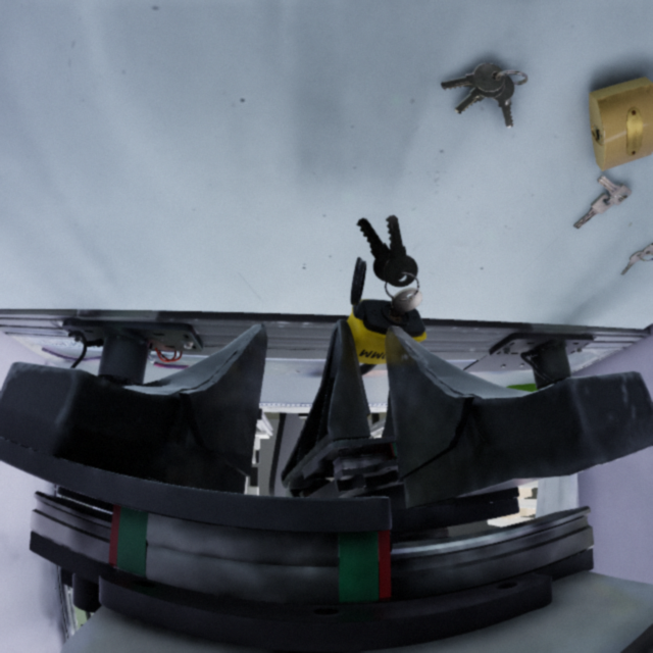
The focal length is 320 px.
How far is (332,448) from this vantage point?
0.141 meters

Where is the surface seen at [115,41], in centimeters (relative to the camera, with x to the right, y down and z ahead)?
(-9.6, -13.0, 8.1)

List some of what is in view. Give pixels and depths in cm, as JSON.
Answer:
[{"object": "small silver keys", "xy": [486, 84], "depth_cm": 10.8}, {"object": "brass padlock", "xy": [616, 110], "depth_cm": 9.1}]

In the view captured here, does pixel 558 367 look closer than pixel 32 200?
No

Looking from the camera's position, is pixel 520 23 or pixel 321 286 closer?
pixel 520 23

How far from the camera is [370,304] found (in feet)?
0.613

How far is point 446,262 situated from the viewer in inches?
9.98

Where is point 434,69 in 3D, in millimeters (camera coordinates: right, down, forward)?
(50, -120, 110)

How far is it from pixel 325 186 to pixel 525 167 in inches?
5.06

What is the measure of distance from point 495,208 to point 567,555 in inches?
8.63

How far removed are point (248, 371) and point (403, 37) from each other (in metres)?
0.157

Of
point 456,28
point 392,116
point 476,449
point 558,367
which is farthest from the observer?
point 558,367

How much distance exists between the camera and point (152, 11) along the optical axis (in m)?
0.074

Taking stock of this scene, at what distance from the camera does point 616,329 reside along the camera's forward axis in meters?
0.403

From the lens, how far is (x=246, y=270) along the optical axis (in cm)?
26.2

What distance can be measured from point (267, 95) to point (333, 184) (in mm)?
69

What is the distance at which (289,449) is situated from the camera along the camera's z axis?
1688mm

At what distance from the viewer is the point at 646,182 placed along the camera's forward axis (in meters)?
0.138
